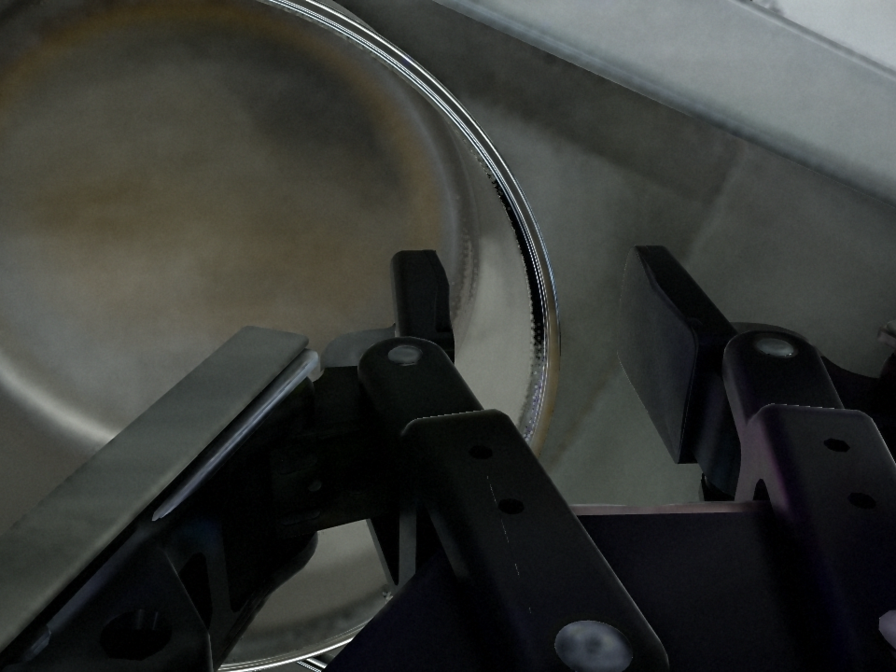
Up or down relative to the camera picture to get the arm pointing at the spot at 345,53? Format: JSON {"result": "up"}
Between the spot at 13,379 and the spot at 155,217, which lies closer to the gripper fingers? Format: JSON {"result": "spot at 155,217"}
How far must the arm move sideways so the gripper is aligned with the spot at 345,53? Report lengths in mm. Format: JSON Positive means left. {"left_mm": 33}
